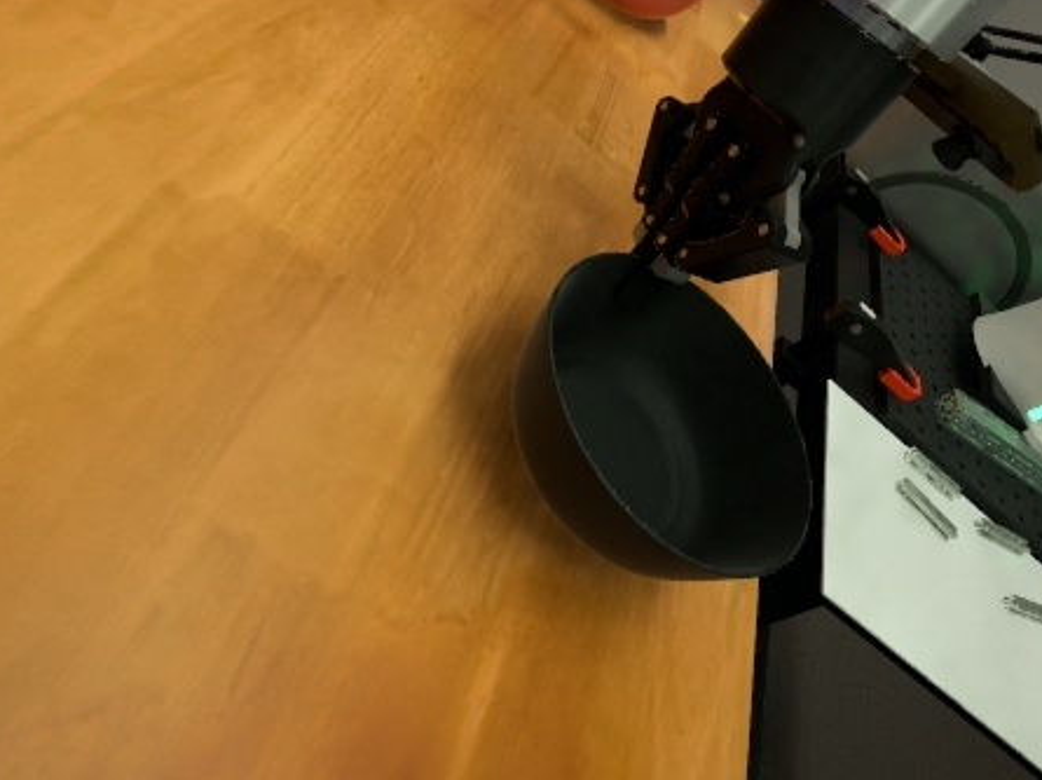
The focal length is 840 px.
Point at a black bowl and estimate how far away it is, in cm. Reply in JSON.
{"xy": [628, 460], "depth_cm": 44.7}
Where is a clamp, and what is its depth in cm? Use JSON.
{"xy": [848, 190], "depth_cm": 84.1}
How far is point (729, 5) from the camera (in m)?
1.051
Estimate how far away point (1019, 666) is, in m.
0.600
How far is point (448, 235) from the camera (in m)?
0.500
